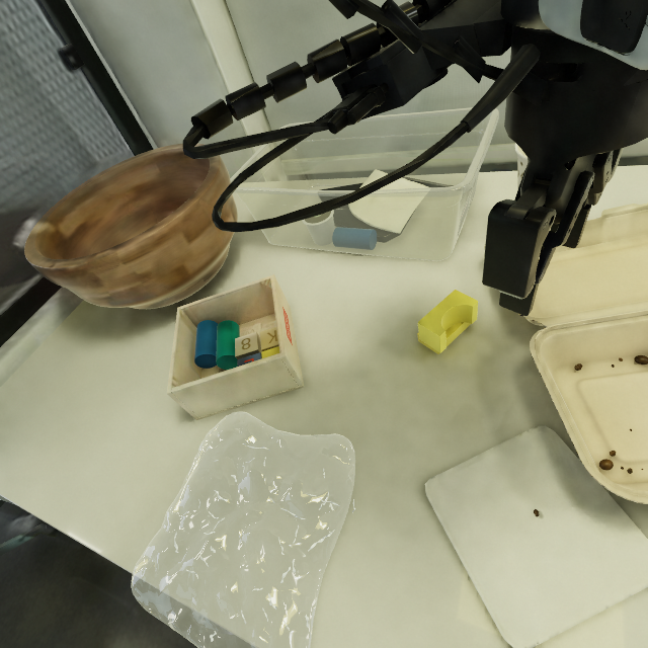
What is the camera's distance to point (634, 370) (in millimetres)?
347

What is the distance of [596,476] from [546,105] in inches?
9.46

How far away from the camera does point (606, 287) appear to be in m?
0.403

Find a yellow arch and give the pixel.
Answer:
[456,304]

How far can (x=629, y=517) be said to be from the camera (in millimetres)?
280

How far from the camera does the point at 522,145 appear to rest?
0.666ft

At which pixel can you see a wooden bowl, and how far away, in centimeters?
(136, 211), 67.3 centimeters

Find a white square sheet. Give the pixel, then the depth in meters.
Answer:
(572, 569), 0.270 meters

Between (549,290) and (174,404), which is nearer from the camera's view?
(549,290)

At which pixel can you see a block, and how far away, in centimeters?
(253, 344), 44.9 centimeters

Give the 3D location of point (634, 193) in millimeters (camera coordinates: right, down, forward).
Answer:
(400, -168, 490)

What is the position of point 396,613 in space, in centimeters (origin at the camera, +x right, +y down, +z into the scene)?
(5.4, 21.5, 28.2)

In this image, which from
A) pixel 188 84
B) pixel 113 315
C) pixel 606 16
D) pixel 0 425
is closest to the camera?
pixel 606 16

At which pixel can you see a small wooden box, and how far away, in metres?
(225,391), 0.411 metres

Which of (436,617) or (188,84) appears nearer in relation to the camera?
(436,617)

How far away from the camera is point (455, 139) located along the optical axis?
6.55 inches

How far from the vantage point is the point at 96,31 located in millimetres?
665

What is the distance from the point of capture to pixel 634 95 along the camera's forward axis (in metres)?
0.165

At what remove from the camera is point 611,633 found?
0.809 ft

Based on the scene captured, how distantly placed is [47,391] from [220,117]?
546 mm

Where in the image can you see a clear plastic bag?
[236, 539]

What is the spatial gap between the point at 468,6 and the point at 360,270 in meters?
0.353

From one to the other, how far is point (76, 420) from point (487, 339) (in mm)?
517
